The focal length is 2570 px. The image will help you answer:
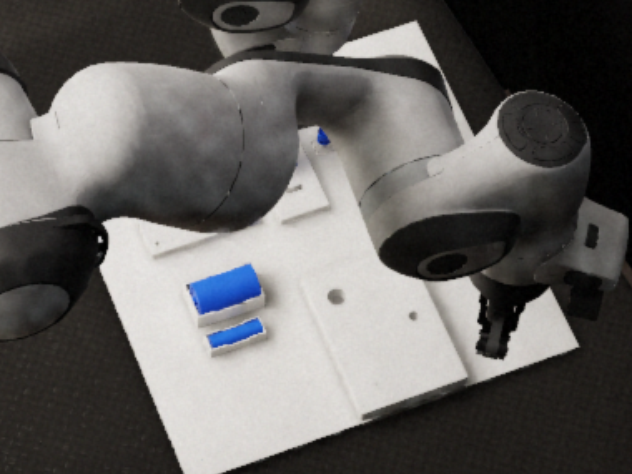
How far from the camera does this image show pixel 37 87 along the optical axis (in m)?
2.484

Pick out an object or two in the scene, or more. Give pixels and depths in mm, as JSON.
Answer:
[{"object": "narrow blue cylinder", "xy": [230, 340], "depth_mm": 2340}, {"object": "large blue cylinder", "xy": [243, 285], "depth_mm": 2346}]

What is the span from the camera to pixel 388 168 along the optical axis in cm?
195.5

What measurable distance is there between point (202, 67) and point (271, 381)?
0.349 meters

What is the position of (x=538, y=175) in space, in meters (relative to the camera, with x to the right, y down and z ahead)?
(0.166, -0.046, 1.923)

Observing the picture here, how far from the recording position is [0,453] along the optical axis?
2296mm

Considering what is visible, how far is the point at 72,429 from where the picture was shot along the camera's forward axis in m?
2.310

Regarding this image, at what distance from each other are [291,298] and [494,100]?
29.7cm

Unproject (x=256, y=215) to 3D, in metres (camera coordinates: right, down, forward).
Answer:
(-0.041, -0.015, 1.802)

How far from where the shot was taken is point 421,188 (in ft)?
6.364

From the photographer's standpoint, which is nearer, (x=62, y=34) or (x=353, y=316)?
(x=353, y=316)

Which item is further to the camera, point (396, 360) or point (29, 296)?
point (396, 360)

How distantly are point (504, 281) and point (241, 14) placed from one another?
318 millimetres

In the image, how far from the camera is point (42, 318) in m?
1.700

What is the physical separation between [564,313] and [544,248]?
374mm

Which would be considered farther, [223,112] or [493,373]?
[493,373]

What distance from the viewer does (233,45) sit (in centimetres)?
222.1

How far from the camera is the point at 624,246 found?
206.6cm
